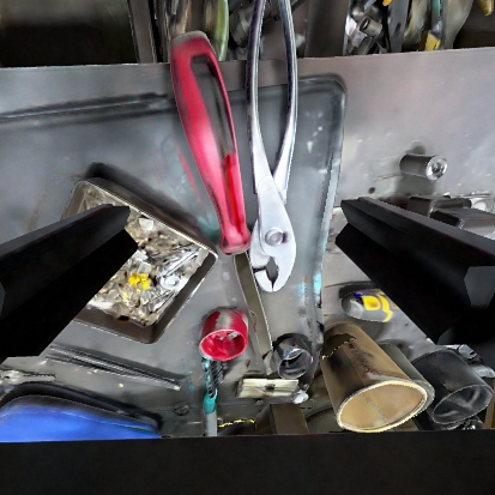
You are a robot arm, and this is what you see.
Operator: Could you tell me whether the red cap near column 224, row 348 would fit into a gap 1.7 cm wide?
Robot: no
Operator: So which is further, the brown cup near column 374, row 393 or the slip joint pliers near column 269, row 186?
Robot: the brown cup
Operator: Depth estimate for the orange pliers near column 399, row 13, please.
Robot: 21.2 cm
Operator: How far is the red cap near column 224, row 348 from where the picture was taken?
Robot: 23.5 cm
